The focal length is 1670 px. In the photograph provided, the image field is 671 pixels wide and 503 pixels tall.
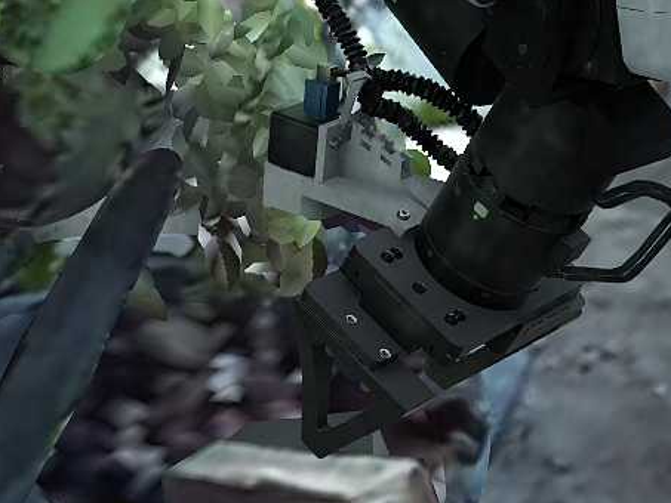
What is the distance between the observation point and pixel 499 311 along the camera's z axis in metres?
0.695

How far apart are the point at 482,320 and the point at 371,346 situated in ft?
0.157

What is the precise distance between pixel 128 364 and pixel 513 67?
19.70 inches

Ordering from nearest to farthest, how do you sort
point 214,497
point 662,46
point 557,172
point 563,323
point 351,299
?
point 662,46, point 557,172, point 351,299, point 563,323, point 214,497

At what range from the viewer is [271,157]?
0.752m

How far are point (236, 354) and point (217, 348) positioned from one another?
0.69 inches

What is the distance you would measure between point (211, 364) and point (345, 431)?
1.156 ft

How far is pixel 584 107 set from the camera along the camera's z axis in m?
0.628

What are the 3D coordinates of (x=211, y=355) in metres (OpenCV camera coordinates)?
(-0.079, 0.066, 1.064)

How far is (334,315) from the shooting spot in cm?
68.0

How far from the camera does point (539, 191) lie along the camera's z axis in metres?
0.653

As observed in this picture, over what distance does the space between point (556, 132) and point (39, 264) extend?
53.4 cm

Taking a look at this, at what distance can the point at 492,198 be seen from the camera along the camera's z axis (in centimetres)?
66.3

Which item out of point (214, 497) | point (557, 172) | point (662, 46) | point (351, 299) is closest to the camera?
point (662, 46)

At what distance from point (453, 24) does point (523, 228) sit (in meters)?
0.087

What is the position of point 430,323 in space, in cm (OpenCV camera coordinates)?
(3.8, 2.9, 67.0)

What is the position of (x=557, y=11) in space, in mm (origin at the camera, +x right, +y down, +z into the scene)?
(77, -83, 579)

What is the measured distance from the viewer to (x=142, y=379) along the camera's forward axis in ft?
3.404

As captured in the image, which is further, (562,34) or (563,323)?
(563,323)

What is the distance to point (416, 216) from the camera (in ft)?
2.329

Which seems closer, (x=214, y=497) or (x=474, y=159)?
(x=474, y=159)

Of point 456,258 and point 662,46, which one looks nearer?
point 662,46

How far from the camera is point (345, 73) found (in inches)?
28.54
